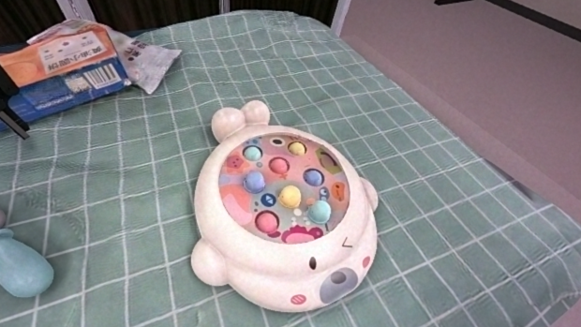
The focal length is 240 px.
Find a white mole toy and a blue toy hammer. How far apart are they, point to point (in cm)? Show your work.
White mole toy: at (305, 238), depth ~ 22.3 cm
Blue toy hammer: at (22, 275), depth ~ 20.3 cm
Difference in the image plane ~ 24.7 cm
Depth difference = 22.3 - 20.3 = 2.0 cm
Straight-line distance = sqrt(difference in the image plane**2 + depth difference**2) = sqrt(24.7**2 + 2.0**2) = 24.8 cm
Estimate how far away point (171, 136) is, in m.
0.343
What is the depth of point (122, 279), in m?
0.233
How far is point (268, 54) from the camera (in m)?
0.492
